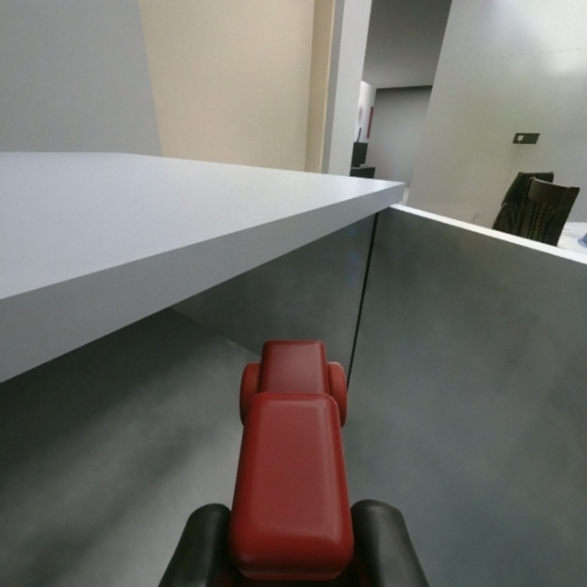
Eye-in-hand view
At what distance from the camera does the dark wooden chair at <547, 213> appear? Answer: 1.174 metres from the camera.
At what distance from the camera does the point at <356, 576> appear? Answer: 0.091 metres from the camera.
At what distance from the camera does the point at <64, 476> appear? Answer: 0.330 metres from the camera.
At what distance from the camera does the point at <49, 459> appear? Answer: 0.346 metres from the camera.
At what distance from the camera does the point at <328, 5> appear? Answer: 1.042 metres from the camera.
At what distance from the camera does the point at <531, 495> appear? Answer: 0.186 metres from the camera.
